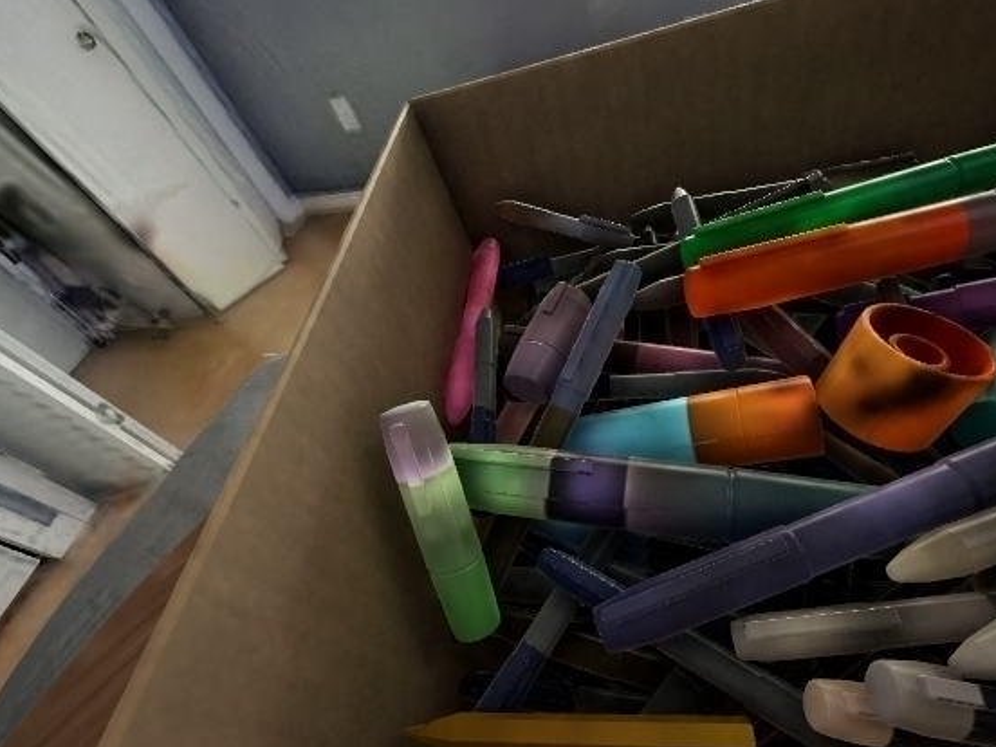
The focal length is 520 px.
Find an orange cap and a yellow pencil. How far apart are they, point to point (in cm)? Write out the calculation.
Orange cap: pixel (913, 381), depth ≈ 9.7 cm
Yellow pencil: pixel (553, 735), depth ≈ 9.5 cm
Gap in the image plane ≈ 9.4 cm
Depth gap = 9.7 - 9.5 = 0.2 cm
Distance = √(gap in the image plane² + depth gap²) = √(9.4² + 0.2²) = 9.4 cm
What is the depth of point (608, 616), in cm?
9.5
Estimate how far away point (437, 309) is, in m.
0.177
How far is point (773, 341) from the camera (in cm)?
14.1
